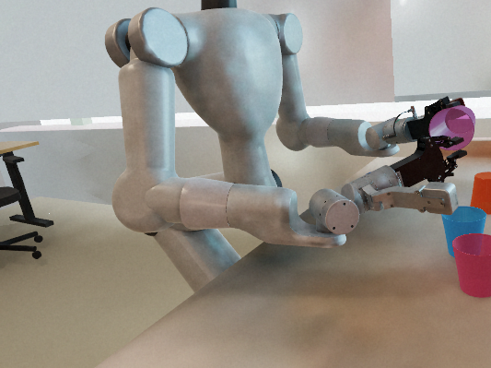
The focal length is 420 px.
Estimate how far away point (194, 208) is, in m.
0.69
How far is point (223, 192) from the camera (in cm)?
69.7
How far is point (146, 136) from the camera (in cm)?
73.5
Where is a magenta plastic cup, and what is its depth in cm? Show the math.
Location: (474, 269)
Opposite edges: (479, 233), (479, 297)
Size in pixels = 297 - 233 = 64 px
Physical size: about 10.5 cm
Depth = focal length * physical size / size in pixels = 420 * 10.5 / 64 = 68.9 cm
